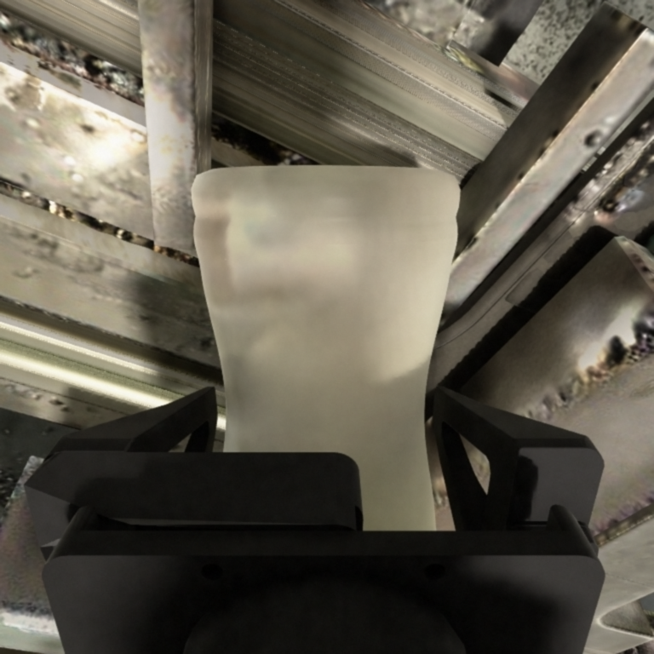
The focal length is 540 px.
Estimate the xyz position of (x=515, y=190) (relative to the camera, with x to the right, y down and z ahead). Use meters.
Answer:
(0.061, -0.044, 0.174)

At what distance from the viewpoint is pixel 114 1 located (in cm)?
17.1

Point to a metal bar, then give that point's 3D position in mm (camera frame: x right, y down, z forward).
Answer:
(552, 143), at (68, -55, 164)

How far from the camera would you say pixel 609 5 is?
0.530 feet

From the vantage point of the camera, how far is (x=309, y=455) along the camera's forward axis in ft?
0.393

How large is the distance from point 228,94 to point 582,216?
134 millimetres

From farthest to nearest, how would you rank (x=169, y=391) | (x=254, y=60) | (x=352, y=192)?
(x=169, y=391)
(x=254, y=60)
(x=352, y=192)

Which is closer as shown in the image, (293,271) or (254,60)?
(293,271)

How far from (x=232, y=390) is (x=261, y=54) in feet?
0.364

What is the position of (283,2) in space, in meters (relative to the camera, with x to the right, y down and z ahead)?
(-0.013, -0.100, 0.167)

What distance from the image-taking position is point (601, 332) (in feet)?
0.585

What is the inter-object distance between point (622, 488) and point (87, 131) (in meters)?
0.231

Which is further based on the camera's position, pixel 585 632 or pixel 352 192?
pixel 352 192

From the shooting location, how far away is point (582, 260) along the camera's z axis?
0.212m

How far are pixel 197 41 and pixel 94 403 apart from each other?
21.0cm

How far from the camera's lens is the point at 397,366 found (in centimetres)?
15.4

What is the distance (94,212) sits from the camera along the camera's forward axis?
21.6cm

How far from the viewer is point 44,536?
11.9 centimetres
